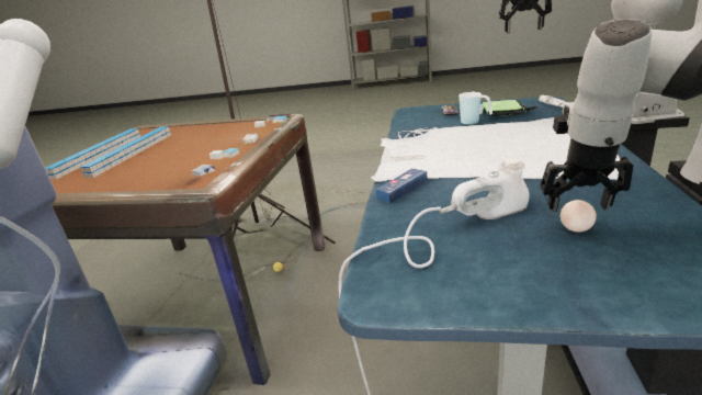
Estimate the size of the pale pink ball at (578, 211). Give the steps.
Actual span ≈ 6.1 cm
Opposite edges: (578, 199), (578, 231)
Span in pixels = 231 - 199 = 32 px
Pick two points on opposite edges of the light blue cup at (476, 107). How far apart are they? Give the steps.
Actual span ≈ 11.3 cm
Opposite edges: (476, 92), (476, 122)
Span in pixels = 122 - 92 = 30 px
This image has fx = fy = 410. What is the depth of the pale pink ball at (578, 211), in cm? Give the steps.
Depth = focal length * actual span / span in pixels = 410 * 6.1 / 32 = 78.2 cm
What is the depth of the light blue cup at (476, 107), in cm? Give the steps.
Depth = focal length * actual span / span in pixels = 410 * 11.3 / 30 = 154.4 cm
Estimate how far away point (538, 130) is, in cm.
137.0
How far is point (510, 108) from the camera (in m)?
1.56
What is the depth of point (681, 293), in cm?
63.0
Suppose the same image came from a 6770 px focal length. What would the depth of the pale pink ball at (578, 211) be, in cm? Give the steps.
Depth = focal length * actual span / span in pixels = 6770 * 6.1 / 32 = 1290.5 cm
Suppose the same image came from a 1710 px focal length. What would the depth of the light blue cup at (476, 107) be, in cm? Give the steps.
Depth = focal length * actual span / span in pixels = 1710 * 11.3 / 30 = 644.1 cm
